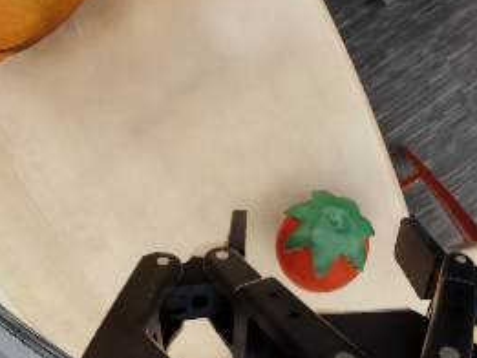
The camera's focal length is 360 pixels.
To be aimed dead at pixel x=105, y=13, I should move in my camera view up.
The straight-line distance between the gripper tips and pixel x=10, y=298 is 220 millimetres.
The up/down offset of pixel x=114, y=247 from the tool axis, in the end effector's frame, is 22 millimetres down.
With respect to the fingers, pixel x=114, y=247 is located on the left.
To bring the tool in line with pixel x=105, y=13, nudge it left.
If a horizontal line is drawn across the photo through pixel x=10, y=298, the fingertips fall above it.
